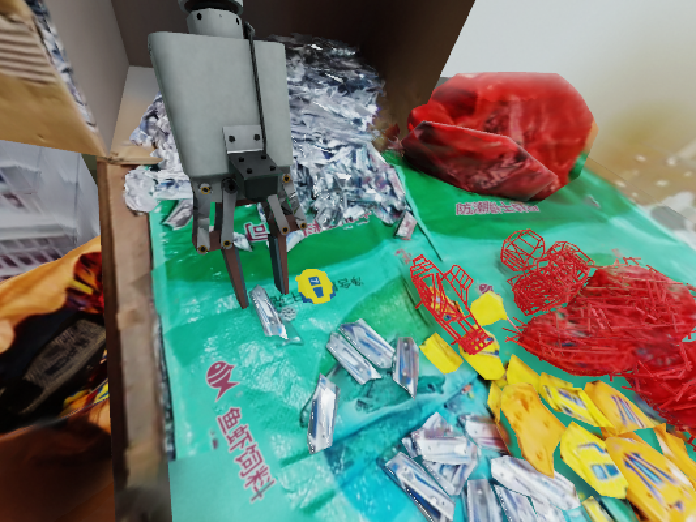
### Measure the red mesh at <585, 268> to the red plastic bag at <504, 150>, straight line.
Around 190 mm.

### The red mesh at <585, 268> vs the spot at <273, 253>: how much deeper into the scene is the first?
Around 126 mm, I think.

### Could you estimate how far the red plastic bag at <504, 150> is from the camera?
426 mm.

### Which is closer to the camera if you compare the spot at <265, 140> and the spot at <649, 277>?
It's the spot at <265, 140>.

